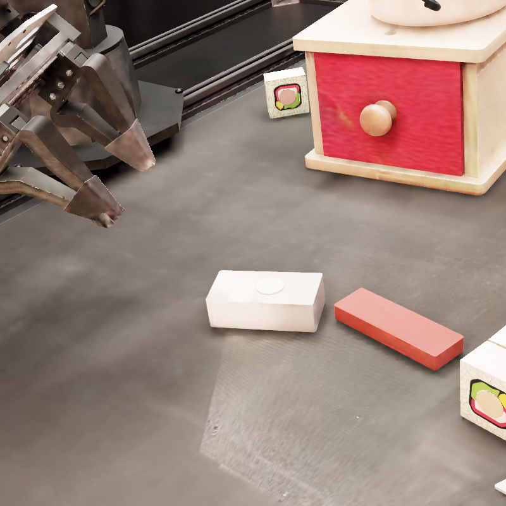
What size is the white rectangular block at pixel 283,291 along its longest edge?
At full length, the white rectangular block at pixel 283,291 measures close to 75 millimetres.
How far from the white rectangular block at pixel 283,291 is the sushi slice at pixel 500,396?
A straight line from the sushi slice at pixel 500,396 to the white rectangular block at pixel 283,291 would be 156 millimetres long.
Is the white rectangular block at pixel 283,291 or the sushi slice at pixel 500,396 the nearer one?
The nearer to the camera, of the white rectangular block at pixel 283,291 and the sushi slice at pixel 500,396, is the sushi slice.
